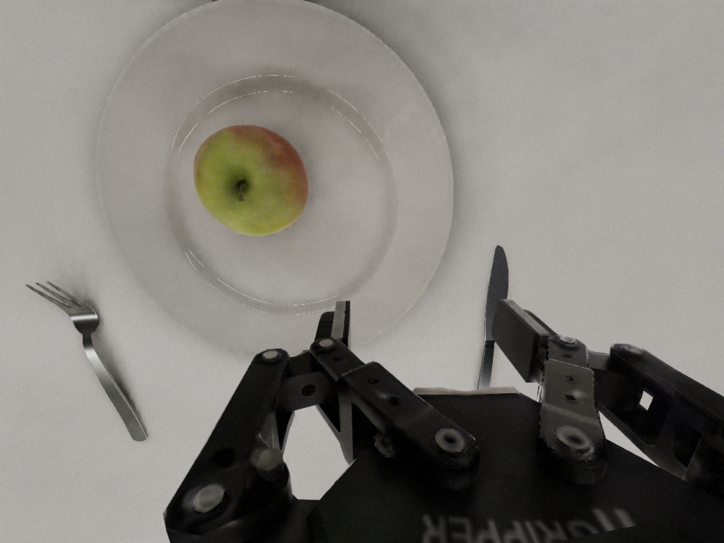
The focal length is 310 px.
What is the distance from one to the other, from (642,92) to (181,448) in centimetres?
52.0

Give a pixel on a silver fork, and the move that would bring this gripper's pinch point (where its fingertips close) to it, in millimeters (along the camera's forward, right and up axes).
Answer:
(90, 322), offset (119, -277, -25)

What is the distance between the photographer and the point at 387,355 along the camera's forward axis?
0.299 m

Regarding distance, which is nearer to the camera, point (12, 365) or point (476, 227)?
point (476, 227)

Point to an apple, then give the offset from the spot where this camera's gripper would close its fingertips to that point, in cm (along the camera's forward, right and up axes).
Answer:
(231, 160), offset (0.6, -10.2, 8.1)

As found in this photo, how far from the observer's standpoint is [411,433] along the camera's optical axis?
0.068m

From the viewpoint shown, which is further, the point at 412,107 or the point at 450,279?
the point at 450,279

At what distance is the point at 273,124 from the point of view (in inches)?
8.98

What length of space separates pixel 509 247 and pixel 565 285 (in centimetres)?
6.4

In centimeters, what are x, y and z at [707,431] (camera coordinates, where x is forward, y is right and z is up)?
(8.0, 8.8, -4.1)

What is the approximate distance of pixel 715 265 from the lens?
0.271 metres

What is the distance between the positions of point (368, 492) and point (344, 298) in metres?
0.201

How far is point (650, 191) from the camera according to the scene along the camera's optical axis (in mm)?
252

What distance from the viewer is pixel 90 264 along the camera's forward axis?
0.271 m

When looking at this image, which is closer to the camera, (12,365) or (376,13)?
(376,13)

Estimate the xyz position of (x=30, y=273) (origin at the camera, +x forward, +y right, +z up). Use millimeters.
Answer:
(274, -289, -2)

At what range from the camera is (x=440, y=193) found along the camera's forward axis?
225mm

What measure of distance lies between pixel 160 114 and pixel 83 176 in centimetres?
9.6

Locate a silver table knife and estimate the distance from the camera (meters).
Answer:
(496, 278), 0.273 meters

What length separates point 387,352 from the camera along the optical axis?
29.8 centimetres
